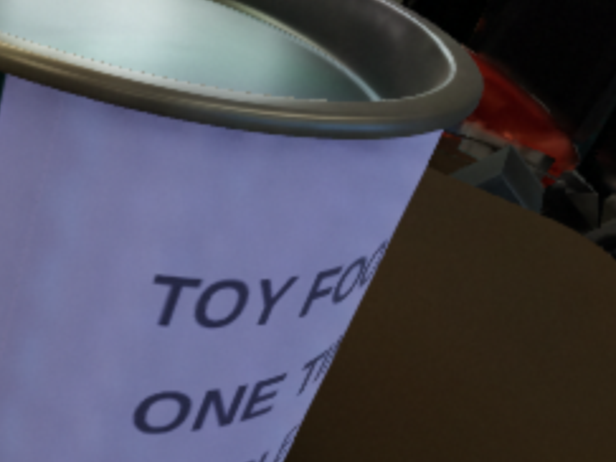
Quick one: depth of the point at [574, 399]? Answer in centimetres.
14.8 cm

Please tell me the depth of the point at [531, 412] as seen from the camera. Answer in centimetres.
14.0 cm

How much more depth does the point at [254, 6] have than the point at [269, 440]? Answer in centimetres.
2.4 cm

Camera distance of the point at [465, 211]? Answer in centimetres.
20.0 cm

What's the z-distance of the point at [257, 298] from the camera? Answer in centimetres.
6.1 cm

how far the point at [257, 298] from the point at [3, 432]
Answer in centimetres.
2.3 cm

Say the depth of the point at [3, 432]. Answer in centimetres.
6.0 cm

